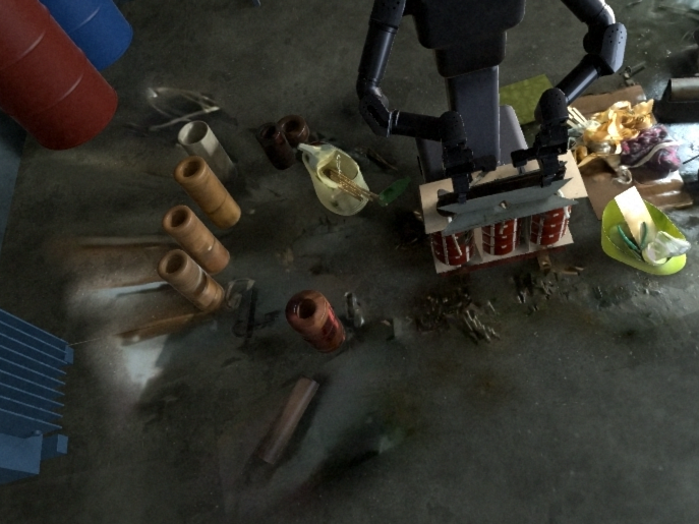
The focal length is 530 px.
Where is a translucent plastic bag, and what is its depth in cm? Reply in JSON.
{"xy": [657, 247], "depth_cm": 214.7}
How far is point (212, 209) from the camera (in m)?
2.642
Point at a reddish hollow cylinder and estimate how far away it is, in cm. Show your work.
Pixel: (319, 325)
Endpoints: (301, 336), (330, 307)
Size in the image = sqrt((330 - 301)^2 + (336 - 307)^2) = 41 px
Real size: about 17.2 cm
Distance from the camera = focal length * real size / size in the image = 530 * 17.2 / 41 = 222.3 cm
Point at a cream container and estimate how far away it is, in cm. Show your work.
Pixel: (329, 172)
Endpoints: (309, 144), (359, 210)
Size in the image = sqrt((359 - 309)^2 + (210 - 144)^2) = 83 px
Real size: about 39.4 cm
Distance from the camera = focal length * real size / size in the image = 530 * 39.4 / 83 = 251.6 cm
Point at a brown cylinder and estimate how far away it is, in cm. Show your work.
Pixel: (220, 210)
Endpoints: (181, 160), (234, 224)
Size in the image = sqrt((234 - 181)^2 + (224 - 160)^2) = 83 px
Real size: about 41.3 cm
Distance from the camera = focal length * real size / size in the image = 530 * 41.3 / 83 = 263.7 cm
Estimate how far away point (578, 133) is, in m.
2.630
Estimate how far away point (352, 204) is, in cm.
261.5
